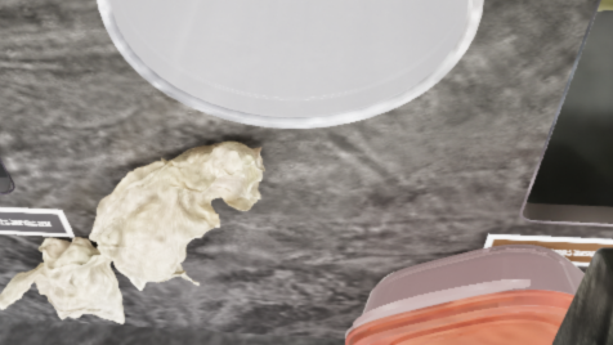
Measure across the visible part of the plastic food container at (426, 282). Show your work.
Actual size ≈ 12.4 cm
Edges: (367, 302), (573, 262)
Apparent size = √((573 - 367)² + (302 - 262)²) = 210 px
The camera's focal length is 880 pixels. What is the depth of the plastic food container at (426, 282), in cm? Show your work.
Depth = focal length · actual size / apparent size = 880 · 12.4 / 210 = 52.0 cm
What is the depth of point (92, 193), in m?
0.53
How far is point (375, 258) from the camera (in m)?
0.56
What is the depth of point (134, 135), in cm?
47.1
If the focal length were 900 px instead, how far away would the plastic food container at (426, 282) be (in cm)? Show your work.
Depth = focal length · actual size / apparent size = 900 · 12.4 / 210 = 53.1 cm
